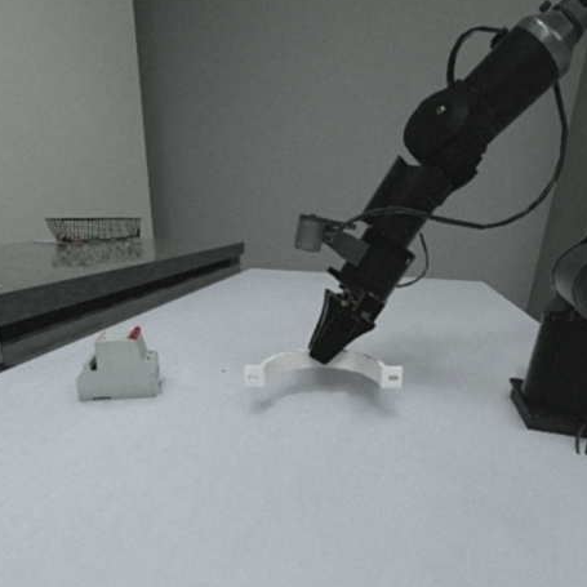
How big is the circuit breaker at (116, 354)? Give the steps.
Actual size ~ 7.3 cm
Endpoints: (115, 330), (119, 399)
Apparent size = sqrt((119 - 115)**2 + (399 - 330)**2) = 69 px
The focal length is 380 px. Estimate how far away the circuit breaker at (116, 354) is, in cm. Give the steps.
Distance = focal length * actual size / apparent size = 380 * 7.3 / 69 = 40.2 cm
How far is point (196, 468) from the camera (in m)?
0.30
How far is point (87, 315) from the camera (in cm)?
62.8
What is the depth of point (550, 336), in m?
0.35
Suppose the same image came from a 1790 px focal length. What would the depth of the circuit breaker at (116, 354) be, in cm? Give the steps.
Distance = focal length * actual size / apparent size = 1790 * 7.3 / 69 = 189.4 cm
